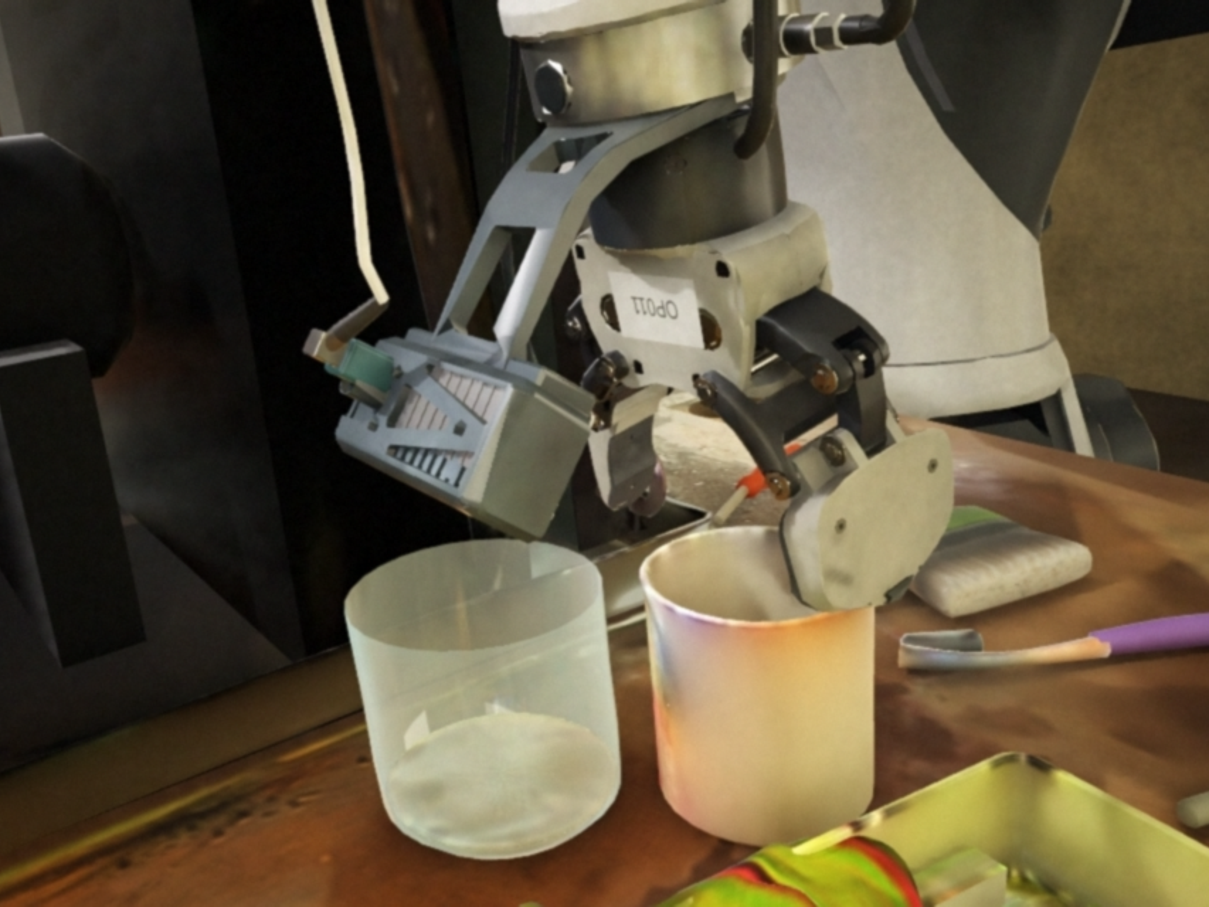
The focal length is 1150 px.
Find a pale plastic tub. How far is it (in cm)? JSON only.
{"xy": [478, 638], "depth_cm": 45.0}
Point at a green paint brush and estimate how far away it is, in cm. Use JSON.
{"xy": [992, 574], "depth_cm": 50.5}
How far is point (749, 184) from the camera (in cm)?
30.6
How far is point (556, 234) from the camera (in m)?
0.271
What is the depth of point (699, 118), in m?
0.288
